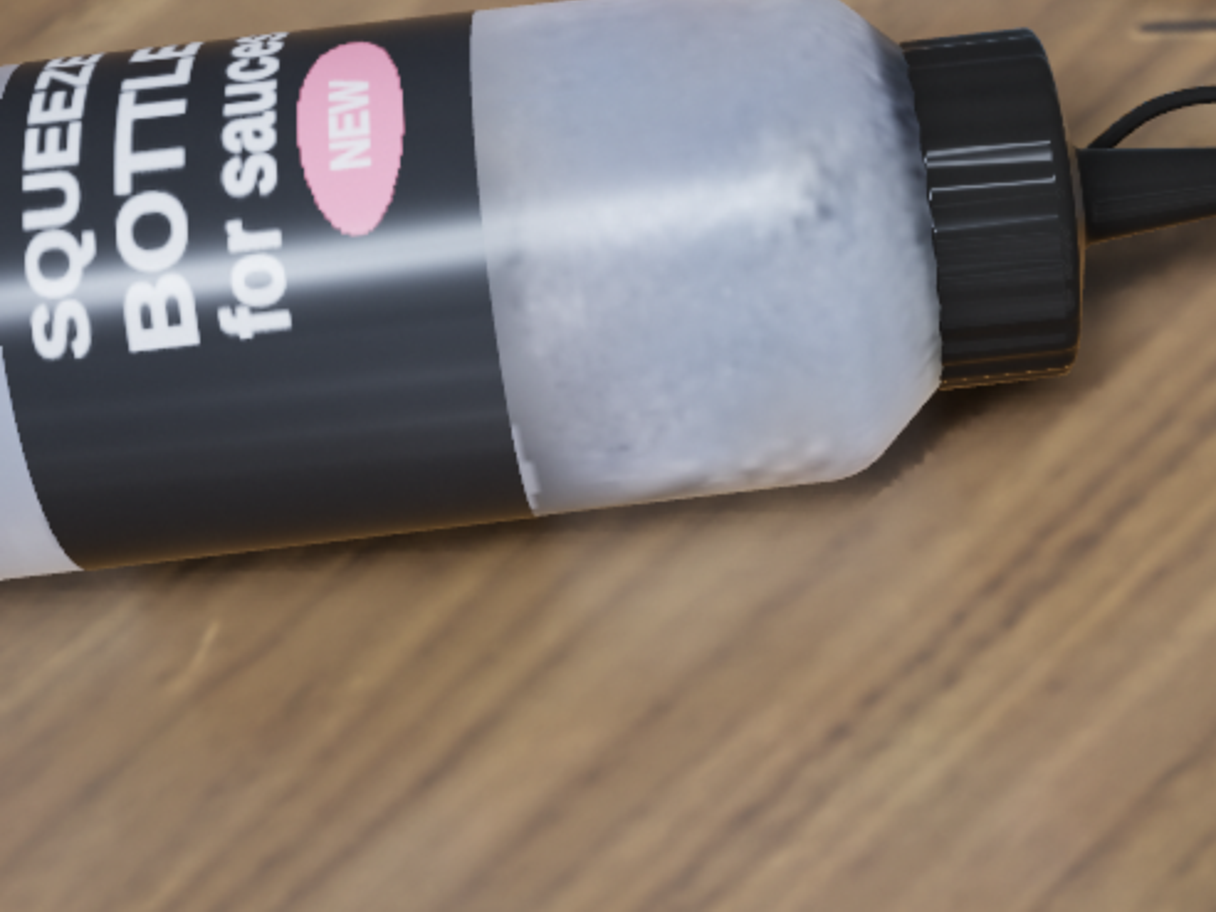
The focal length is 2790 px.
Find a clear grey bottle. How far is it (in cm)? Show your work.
Pixel: (218, 223)
Endpoints: (422, 17), (480, 523)
Apparent span = √((480 - 422)² + (523 - 17)²) = 509 px
Real span ≈ 6.0 cm
Distance = focal length · real span / apparent span = 2790 · 6.0 / 509 = 32.9 cm
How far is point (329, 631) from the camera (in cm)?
35.1
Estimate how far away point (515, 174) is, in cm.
31.2
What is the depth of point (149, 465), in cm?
31.6
